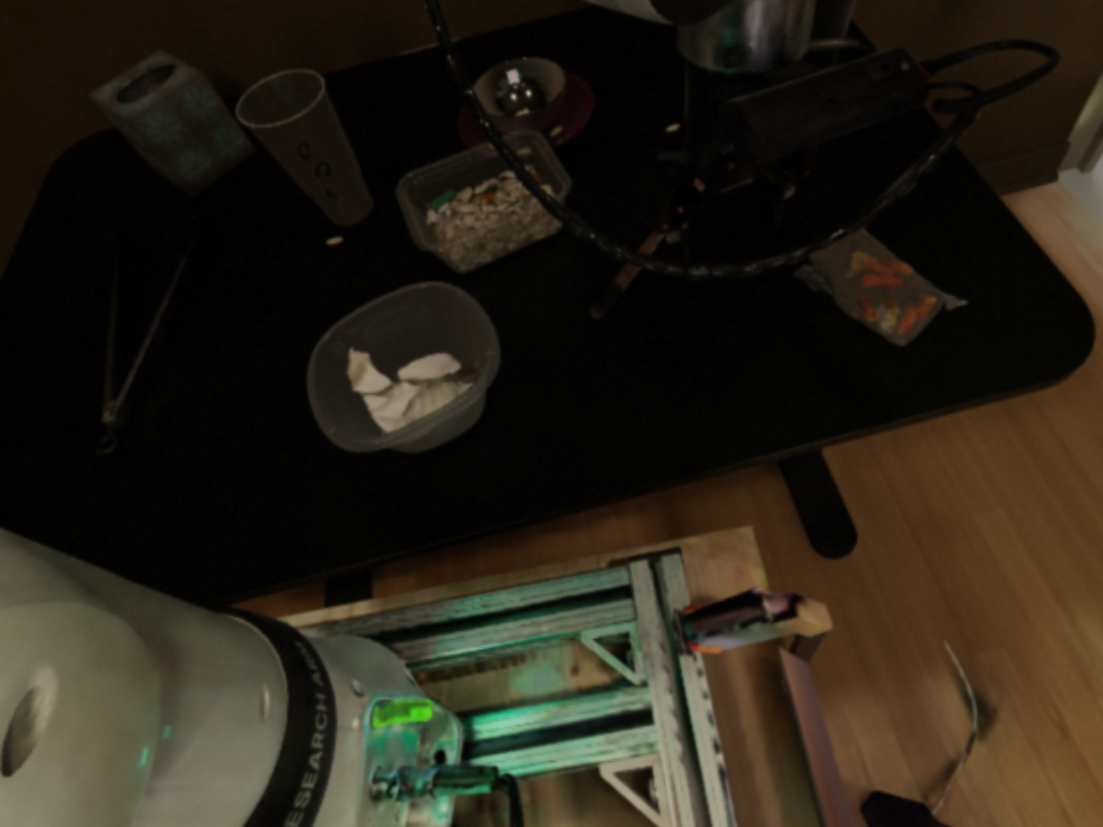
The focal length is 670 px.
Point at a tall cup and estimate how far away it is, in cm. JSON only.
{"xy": [309, 130], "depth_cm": 72.3}
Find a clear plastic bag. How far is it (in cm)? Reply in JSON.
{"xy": [877, 295], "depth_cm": 64.9}
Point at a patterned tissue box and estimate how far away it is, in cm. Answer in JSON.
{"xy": [194, 144], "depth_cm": 90.1}
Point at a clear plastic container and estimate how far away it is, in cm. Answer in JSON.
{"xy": [447, 178], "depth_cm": 79.8}
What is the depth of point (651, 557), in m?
0.475
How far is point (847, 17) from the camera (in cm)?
80.0
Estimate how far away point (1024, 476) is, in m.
1.246
